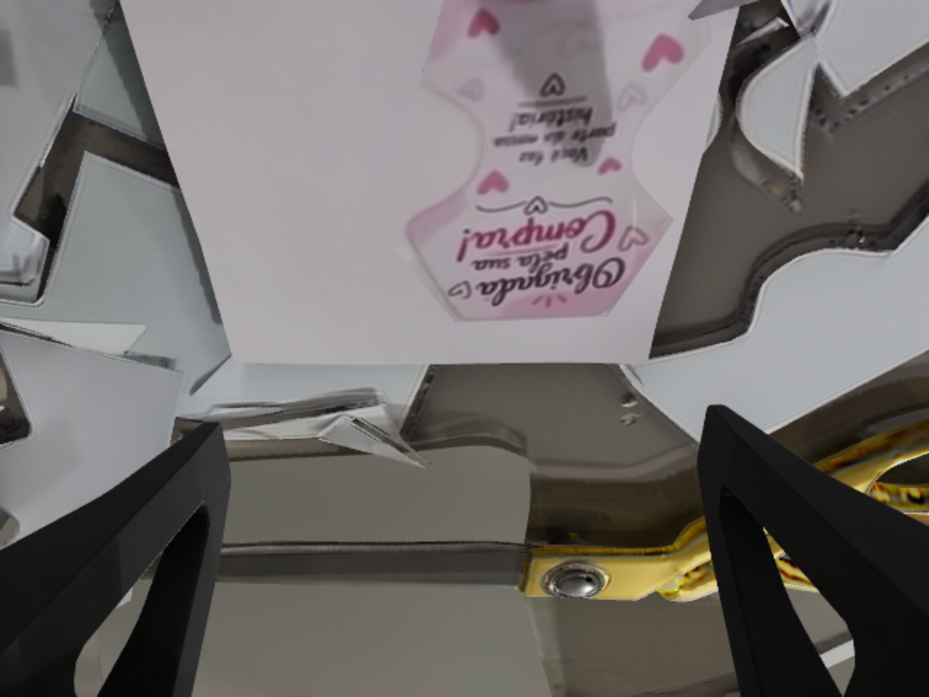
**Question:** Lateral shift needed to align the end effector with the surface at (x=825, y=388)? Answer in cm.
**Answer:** 8.1 centimeters right

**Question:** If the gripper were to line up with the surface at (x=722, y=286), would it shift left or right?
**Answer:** right

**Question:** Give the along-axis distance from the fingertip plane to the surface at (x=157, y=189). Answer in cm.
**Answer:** ~2.6 centimeters

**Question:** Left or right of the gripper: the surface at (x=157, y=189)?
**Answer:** left

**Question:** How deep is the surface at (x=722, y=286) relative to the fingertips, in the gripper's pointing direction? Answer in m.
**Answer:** ~0.037 meters

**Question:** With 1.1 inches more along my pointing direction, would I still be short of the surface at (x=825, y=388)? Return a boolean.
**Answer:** true

